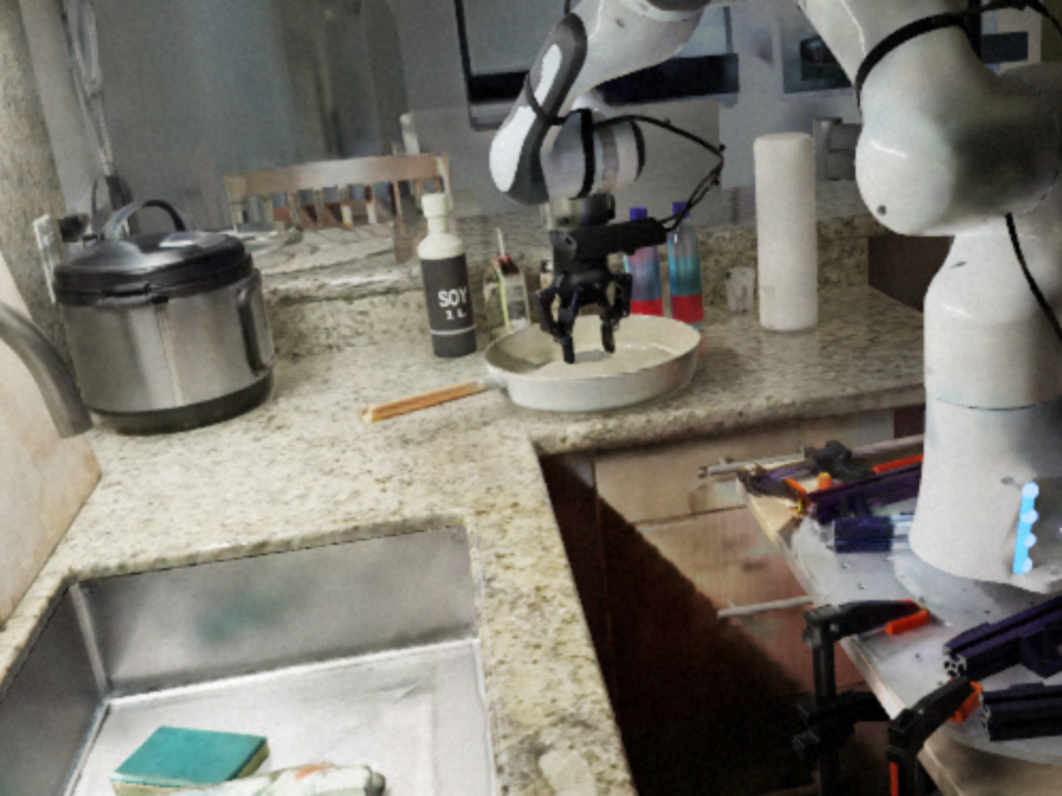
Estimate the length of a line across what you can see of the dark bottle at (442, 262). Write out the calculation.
Actual span: about 24.1 cm
Edge pixels: (433, 193), (456, 357)
Span in pixels = sqrt((456 - 433)^2 + (357 - 193)^2) = 166 px
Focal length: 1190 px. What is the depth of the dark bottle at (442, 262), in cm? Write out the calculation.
Distance = focal length * actual span / span in pixels = 1190 * 24.1 / 166 = 172.8 cm
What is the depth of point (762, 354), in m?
1.67
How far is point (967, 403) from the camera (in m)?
0.92
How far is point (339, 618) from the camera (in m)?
1.24
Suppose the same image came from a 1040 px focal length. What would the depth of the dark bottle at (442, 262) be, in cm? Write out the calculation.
Distance = focal length * actual span / span in pixels = 1040 * 24.1 / 166 = 151.0 cm
